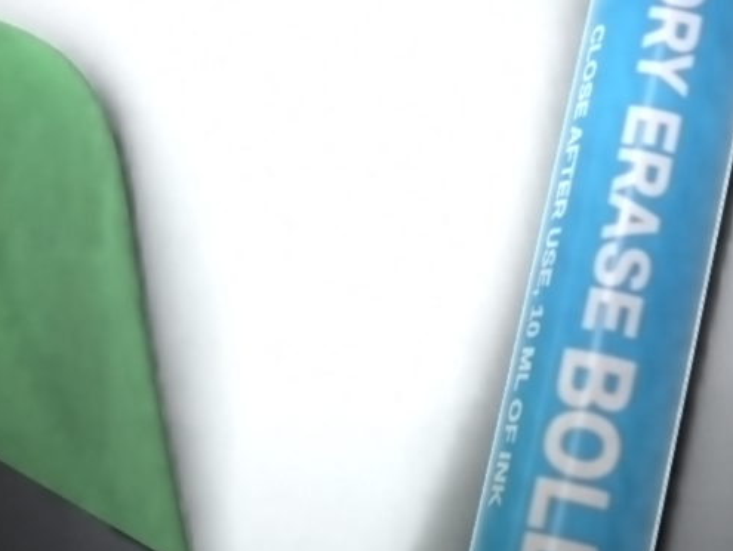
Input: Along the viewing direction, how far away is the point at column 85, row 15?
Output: 16.3 centimeters.
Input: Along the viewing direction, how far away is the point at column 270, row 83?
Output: 15.3 centimeters.
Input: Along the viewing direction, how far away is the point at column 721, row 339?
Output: 12.9 centimeters.
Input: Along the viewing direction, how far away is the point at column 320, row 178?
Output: 14.7 centimeters.
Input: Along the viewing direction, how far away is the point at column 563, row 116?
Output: 14.0 centimeters.
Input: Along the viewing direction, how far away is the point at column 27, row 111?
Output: 13.5 centimeters.
